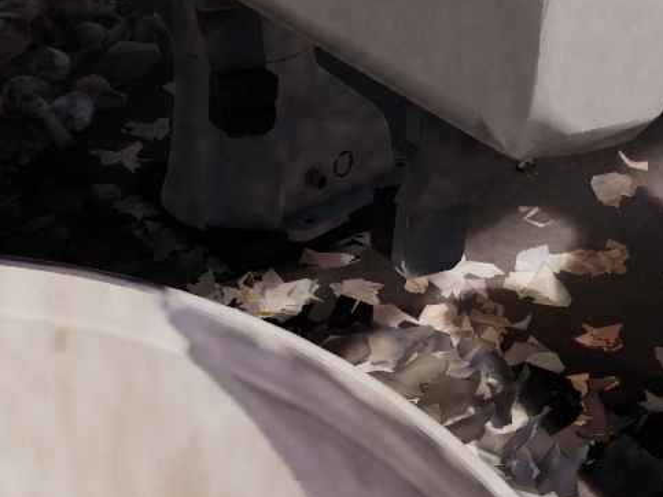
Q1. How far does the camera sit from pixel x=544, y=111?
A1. 216 mm

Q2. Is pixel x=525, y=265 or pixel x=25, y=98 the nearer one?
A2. pixel x=525, y=265

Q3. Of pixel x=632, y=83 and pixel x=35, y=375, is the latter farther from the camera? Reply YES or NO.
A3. YES

